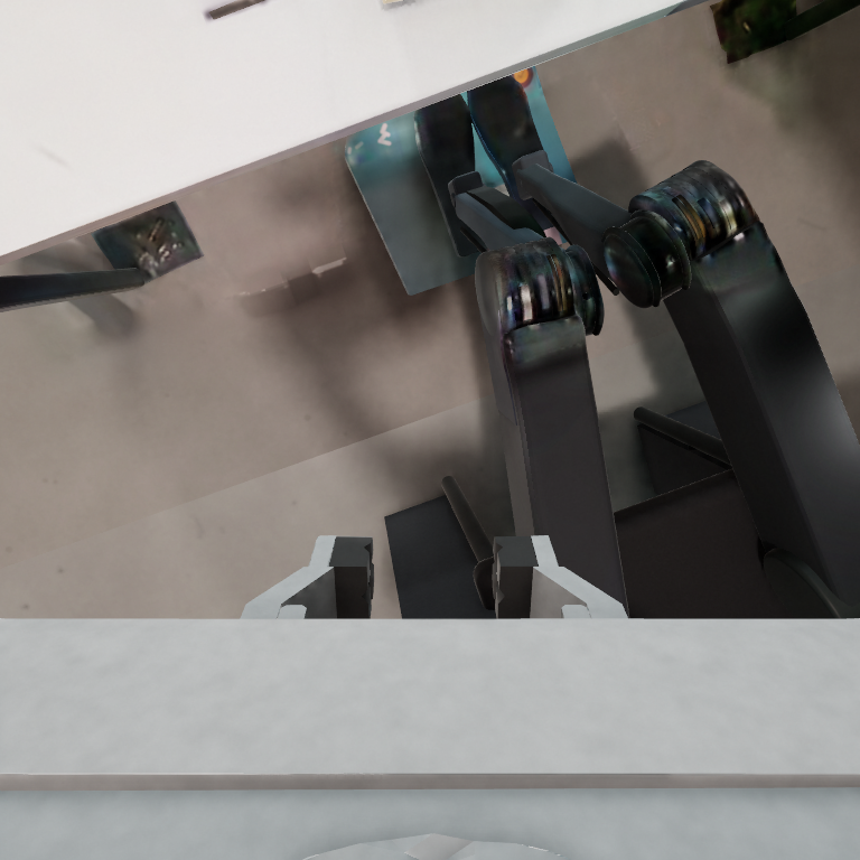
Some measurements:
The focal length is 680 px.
Please estimate how far pixel (x=235, y=8) lies ahead of the gripper tips along its pointing axis. No need to be exact. Tell me briefly.
Roughly 11 inches ahead of the tips.
Along the approach direction, how far is pixel (x=279, y=94) past the fingertips? No need to be exact. Tell me briefly.
Approx. 11 inches.
Along the approach direction, how far is pixel (x=311, y=104) past the fingertips? No need to be exact. Tell me briefly.
Looks like 11 inches.
Before approaching pixel (x=279, y=94), how far must I move horizontally and vertically to be lined up? No need to be exact. Tell me briefly.
Correction is 4 inches to the left and 5 inches up.
Horizontal and vertical move so the jaws point at pixel (x=235, y=8)? No need to be exact. Tell me briefly.
The offset is 4 inches to the left and 7 inches up.
How far do I shift left or right to line up with pixel (x=311, y=104)? No need to be exact. Tell me briefly.
It comes to 3 inches to the left.
